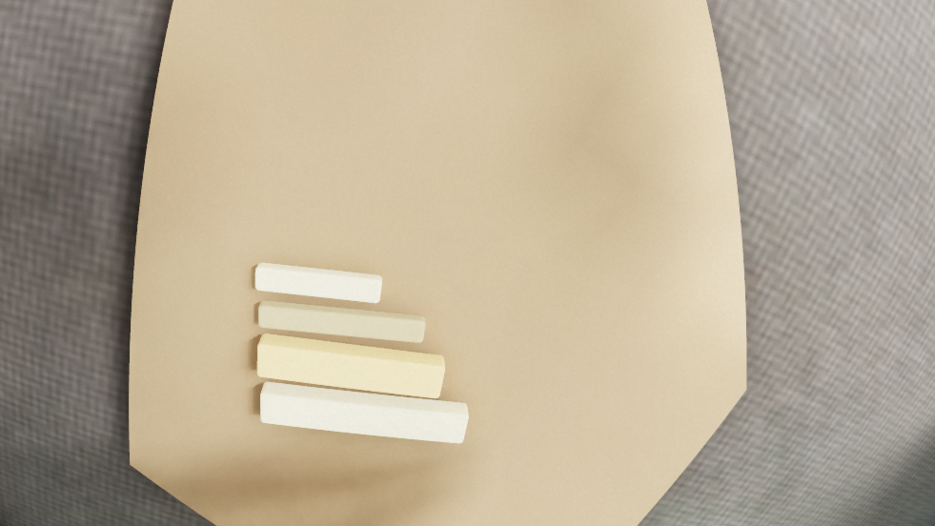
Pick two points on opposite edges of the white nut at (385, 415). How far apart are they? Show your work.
Real size ≈ 4.4 cm
Edges: (260, 402), (466, 424)
Size in pixels = √((466 - 260)² + (424 - 402)²) = 207 px
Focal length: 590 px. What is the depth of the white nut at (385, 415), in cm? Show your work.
Distance from the camera = focal length · real size / size in pixels = 590 · 4.4 / 207 = 12.5 cm
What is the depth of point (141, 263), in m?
0.111
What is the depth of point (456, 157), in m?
0.103
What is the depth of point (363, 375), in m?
0.118
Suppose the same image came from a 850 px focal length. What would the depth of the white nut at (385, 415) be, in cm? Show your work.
Distance from the camera = focal length · real size / size in pixels = 850 · 4.4 / 207 = 18.1 cm
